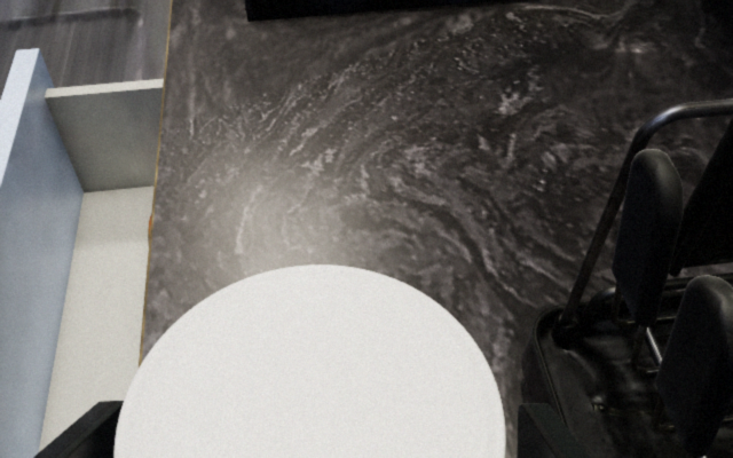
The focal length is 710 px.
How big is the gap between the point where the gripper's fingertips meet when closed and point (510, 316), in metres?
0.210

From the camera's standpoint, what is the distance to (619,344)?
339 mm

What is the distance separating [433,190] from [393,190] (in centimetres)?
2.4

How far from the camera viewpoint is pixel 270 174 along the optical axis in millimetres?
437

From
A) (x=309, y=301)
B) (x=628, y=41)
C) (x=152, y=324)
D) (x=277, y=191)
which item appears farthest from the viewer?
(x=628, y=41)

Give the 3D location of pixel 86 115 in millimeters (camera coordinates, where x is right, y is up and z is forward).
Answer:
(-242, 99, 617)

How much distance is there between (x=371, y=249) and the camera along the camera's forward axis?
39.8cm

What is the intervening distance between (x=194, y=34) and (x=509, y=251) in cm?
29.6

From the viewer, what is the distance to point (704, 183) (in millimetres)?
251

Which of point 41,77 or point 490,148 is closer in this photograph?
point 490,148

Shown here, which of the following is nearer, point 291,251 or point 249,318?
point 249,318

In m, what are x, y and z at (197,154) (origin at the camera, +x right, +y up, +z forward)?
(-0.106, 0.047, 0.450)

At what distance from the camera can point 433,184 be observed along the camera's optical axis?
430 millimetres

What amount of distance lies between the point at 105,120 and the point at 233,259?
0.299 metres

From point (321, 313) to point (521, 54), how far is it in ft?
1.336

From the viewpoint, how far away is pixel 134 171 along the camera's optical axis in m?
0.673

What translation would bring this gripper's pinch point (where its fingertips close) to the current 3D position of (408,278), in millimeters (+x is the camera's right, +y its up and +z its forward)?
(32, 21, 209)

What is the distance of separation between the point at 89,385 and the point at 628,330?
1.330ft

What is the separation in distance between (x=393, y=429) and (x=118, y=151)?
0.576 metres

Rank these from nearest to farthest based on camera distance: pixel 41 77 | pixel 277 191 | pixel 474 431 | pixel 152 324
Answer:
pixel 474 431
pixel 152 324
pixel 277 191
pixel 41 77

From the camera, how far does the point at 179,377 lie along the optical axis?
0.145 metres

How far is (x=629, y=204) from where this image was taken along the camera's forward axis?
8.88 inches

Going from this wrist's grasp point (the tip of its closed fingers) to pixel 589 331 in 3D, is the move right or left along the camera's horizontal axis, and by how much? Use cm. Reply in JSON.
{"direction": "right", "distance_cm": 11.3}

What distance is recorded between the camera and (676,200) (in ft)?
0.657

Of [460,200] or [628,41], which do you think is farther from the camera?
[628,41]

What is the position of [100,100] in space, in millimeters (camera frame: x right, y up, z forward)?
(-227, 110, 608)

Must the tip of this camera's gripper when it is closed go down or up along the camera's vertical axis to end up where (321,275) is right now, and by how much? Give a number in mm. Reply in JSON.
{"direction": "up", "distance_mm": 37}
